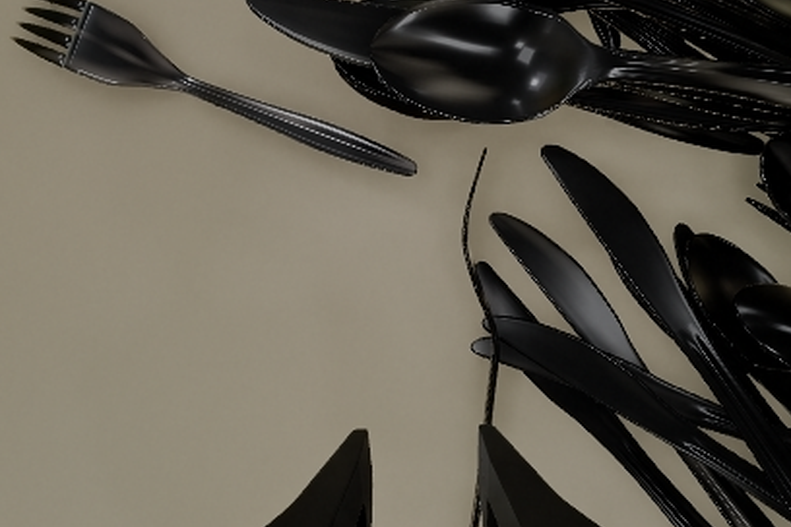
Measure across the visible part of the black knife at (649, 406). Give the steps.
Actual size ≈ 10.5 cm
Opposite edges: (502, 315), (769, 482)
Size in the image = √((769 - 502)² + (482 - 315)²) = 315 px
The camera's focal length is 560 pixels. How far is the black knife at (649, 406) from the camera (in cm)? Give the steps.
Distance = focal length · actual size / size in the image = 560 · 10.5 / 315 = 18.7 cm
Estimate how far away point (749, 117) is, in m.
0.155
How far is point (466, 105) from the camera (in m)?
0.141
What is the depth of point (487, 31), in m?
0.140
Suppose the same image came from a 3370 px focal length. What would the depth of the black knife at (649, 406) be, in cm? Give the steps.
Distance = focal length · actual size / size in the image = 3370 · 10.5 / 315 = 112.3 cm
